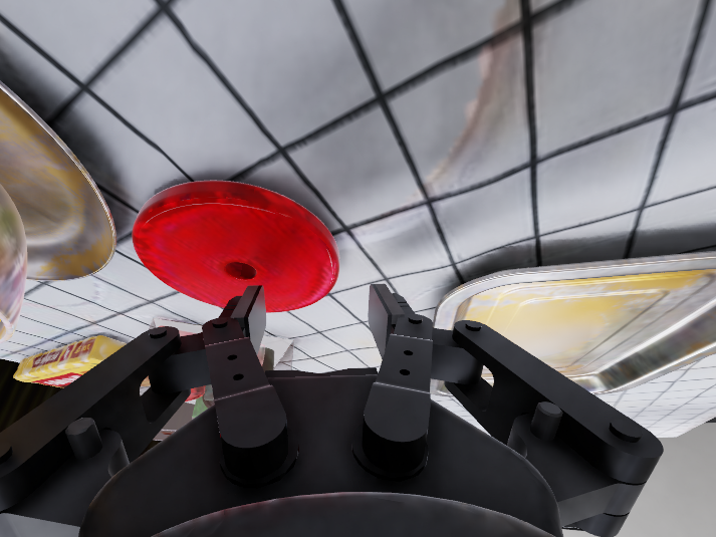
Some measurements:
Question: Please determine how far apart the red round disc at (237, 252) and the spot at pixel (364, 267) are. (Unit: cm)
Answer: 6.9 centimetres

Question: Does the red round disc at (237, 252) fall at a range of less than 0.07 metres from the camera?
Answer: no

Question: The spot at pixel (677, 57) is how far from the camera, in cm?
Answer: 10.3 centimetres

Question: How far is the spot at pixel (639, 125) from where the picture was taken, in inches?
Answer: 4.7 inches

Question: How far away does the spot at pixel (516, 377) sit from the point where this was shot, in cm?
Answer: 8.7 centimetres

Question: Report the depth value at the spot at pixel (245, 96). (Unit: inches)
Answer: 4.0 inches

